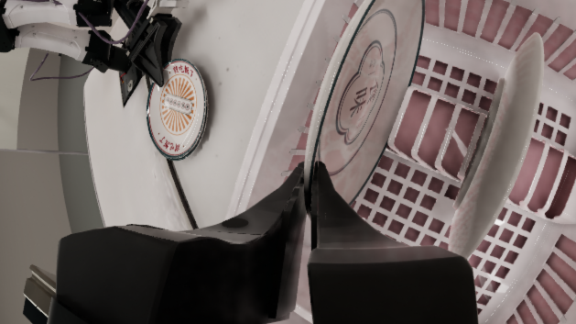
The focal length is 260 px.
1. In this image, how far are the gripper's fingertips from the white plate at pixel <526, 80>? I need it in inches. Format: JSON
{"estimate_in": 4.5}
